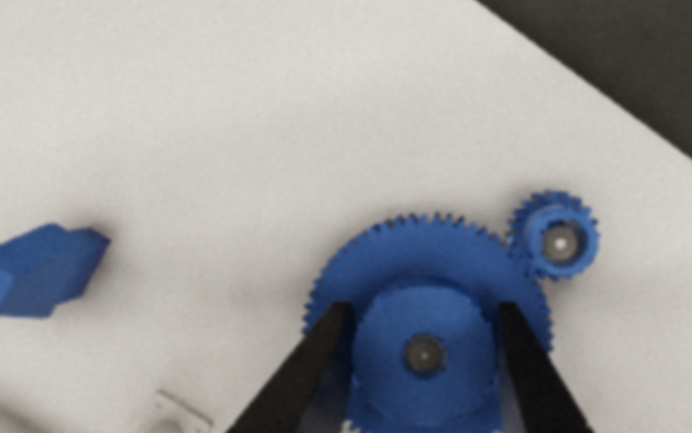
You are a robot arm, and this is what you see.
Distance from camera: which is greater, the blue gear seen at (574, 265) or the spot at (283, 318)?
The spot at (283, 318), it's more distant.
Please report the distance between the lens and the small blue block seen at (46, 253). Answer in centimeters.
12.6cm or so.
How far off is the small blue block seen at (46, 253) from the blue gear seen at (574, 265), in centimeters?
Estimated: 11.8cm.
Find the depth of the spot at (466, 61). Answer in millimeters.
I'd say 116mm.
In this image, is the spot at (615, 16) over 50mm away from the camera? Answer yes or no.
yes
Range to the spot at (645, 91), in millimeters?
I'd estimate 111mm.
